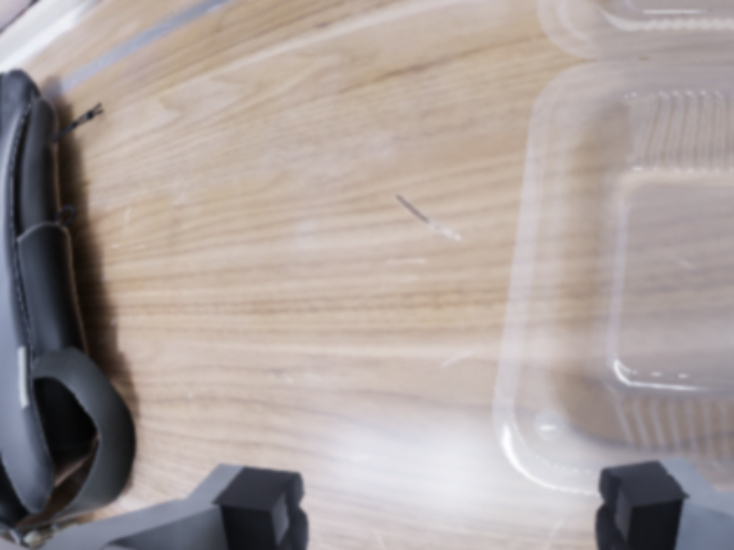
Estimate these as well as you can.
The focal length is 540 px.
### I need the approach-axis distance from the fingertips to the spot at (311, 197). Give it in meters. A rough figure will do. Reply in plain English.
The along-axis distance from the fingertips to the spot at (311, 197) works out to 0.17 m.

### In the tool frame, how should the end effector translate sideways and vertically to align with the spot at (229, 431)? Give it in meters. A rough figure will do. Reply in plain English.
Aligning the claw with the spot at (229, 431) in the end effector's frame takes 0.11 m to the left and 0.05 m down.

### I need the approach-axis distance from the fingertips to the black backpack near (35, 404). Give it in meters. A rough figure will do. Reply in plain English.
The along-axis distance from the fingertips to the black backpack near (35, 404) works out to 0.15 m.

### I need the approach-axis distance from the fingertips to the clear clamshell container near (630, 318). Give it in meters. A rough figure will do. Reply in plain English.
The along-axis distance from the fingertips to the clear clamshell container near (630, 318) works out to 0.09 m.

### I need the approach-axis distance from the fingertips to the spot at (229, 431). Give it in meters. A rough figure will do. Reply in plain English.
The along-axis distance from the fingertips to the spot at (229, 431) works out to 0.15 m.

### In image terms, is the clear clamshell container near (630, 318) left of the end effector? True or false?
false

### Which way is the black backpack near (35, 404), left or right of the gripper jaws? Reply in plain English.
To bring the tool in line with the black backpack near (35, 404), nudge it left.

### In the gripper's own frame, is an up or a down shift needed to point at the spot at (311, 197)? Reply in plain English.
In gripper coordinates, pointing straight at the spot at (311, 197) requires the gripper to move up.

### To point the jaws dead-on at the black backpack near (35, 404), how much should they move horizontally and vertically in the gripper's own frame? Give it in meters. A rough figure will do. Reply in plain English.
Aligning the claw with the black backpack near (35, 404) in gripper coordinates takes 0.24 m to the left and 0.06 m down.

